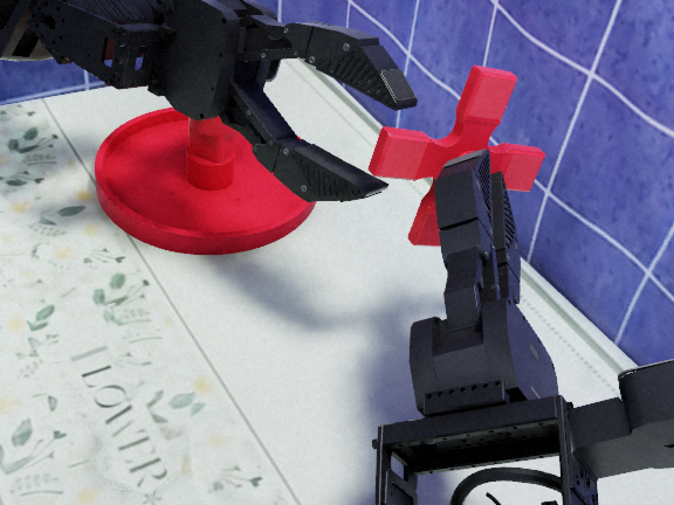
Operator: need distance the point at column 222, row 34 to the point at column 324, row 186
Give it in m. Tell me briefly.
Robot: Somewhere around 0.121 m.
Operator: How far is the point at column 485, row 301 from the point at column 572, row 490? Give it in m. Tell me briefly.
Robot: About 0.130 m apart.
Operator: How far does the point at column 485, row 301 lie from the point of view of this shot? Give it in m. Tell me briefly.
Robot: Close to 0.475 m.
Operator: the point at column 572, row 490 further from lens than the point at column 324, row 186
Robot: No.
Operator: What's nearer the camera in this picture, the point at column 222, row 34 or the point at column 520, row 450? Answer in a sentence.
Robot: The point at column 520, row 450 is nearer.
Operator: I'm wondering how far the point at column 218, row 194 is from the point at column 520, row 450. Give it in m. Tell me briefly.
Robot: Roughly 0.417 m.
